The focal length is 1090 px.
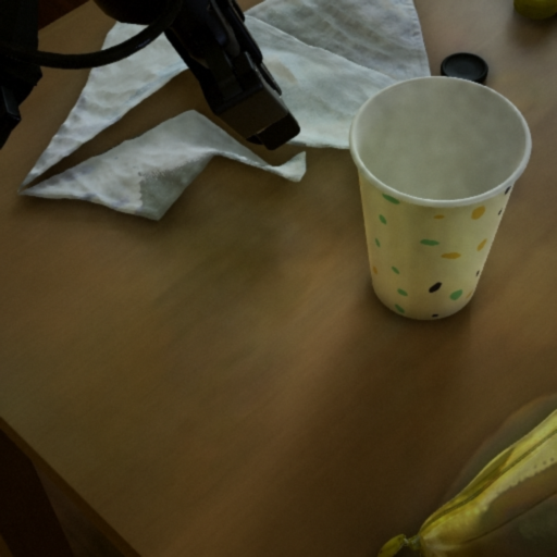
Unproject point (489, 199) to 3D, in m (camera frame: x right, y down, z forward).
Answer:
(0.101, -0.038, 0.521)

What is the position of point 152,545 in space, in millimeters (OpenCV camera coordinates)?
(-61, 130, 530)

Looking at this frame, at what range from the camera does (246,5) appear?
792 mm

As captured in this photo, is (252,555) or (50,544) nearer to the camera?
(252,555)

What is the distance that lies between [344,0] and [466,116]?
219 millimetres

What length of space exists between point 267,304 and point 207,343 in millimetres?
42

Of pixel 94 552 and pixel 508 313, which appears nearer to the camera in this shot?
pixel 508 313

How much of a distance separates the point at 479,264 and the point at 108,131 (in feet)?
0.899

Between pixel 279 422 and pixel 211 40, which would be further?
pixel 279 422

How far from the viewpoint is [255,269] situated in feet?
2.086

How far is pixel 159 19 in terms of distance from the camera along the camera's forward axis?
1.448 feet

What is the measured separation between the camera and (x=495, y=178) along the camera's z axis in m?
0.580

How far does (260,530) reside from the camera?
53.2cm

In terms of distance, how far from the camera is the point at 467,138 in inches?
22.99

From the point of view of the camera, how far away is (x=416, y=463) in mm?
551

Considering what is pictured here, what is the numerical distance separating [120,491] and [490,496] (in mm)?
185

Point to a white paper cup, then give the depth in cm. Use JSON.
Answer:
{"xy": [449, 173], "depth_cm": 60.5}

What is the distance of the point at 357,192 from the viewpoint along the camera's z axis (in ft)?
2.200
